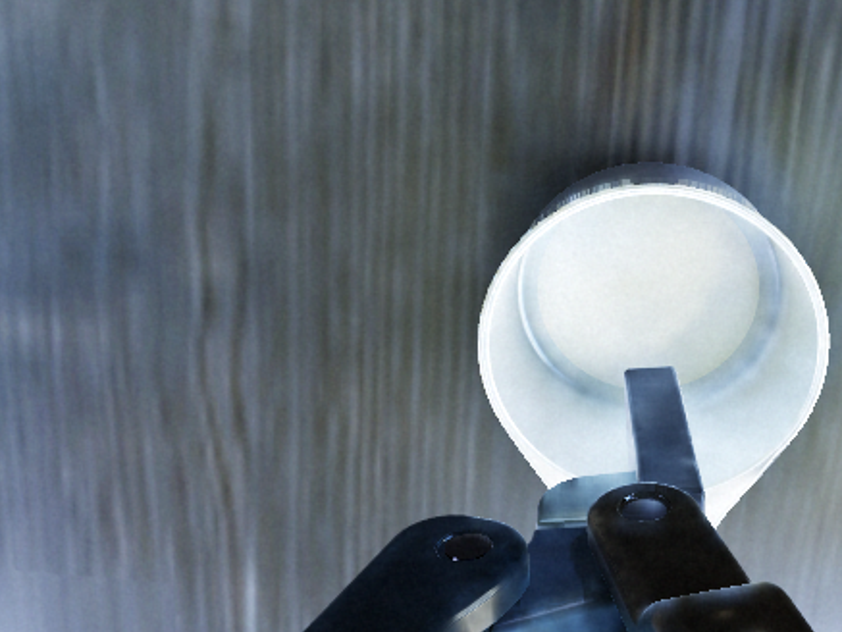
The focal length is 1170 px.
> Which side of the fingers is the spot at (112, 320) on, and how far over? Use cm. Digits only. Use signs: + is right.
-13
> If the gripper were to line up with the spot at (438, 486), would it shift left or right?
left
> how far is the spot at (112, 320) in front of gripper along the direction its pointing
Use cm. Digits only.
8
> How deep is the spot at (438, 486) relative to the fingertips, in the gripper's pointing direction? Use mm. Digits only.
83
